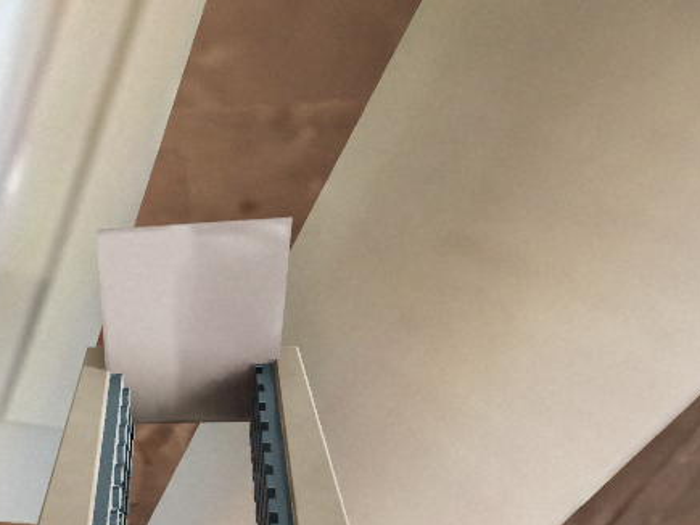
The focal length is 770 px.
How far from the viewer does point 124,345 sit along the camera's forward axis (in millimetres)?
114

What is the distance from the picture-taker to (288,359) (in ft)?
0.408

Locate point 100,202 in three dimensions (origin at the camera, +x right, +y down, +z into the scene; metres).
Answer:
(-0.046, -0.011, 0.136)

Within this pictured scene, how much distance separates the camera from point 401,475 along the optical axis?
0.575ft

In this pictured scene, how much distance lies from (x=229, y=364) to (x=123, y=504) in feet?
0.092

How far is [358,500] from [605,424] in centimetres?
5.7

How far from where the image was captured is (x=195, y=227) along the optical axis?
0.107 m

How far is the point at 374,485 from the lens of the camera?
0.178 meters

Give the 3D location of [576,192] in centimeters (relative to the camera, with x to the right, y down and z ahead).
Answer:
(3.7, -1.1, 14.3)

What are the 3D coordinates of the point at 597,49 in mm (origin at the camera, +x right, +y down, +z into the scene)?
(36, -32, 133)

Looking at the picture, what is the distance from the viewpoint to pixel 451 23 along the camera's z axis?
0.131 meters

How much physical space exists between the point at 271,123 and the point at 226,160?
10 mm

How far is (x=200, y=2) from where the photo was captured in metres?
0.122

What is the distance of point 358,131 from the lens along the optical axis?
13.9cm

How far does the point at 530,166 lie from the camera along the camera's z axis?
14.2 cm
